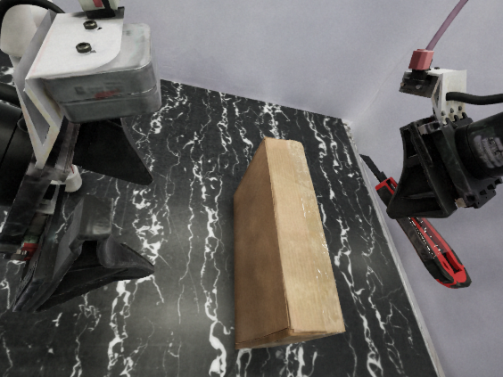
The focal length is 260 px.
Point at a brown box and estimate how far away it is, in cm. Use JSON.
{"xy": [280, 281], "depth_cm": 28.4}
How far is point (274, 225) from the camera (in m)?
0.323
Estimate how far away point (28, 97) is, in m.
0.097
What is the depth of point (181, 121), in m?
0.633
